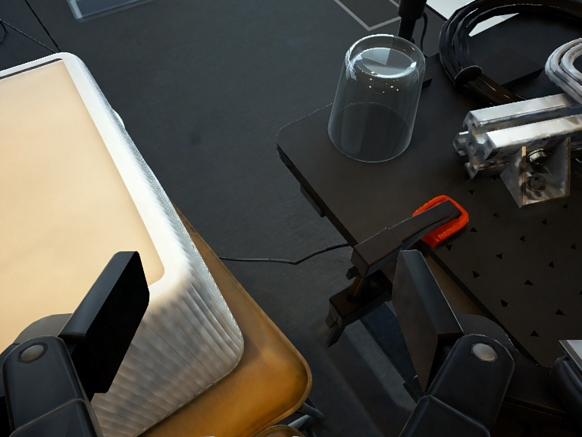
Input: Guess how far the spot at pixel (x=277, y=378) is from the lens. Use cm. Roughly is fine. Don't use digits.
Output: Thirty-one centimetres
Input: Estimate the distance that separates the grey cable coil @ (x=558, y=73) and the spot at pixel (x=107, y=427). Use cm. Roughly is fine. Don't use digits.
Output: Forty-three centimetres
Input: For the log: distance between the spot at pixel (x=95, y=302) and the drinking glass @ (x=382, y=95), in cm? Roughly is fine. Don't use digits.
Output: Twenty-four centimetres
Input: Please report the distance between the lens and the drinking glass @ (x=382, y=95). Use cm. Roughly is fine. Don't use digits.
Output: Twenty-seven centimetres
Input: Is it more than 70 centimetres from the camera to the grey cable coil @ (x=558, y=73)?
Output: Nope
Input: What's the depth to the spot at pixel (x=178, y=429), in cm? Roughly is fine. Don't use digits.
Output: Thirty centimetres
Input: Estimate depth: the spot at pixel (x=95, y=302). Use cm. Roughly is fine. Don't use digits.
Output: Ten centimetres
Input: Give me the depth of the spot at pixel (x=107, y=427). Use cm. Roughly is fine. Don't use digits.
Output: Twenty-six centimetres
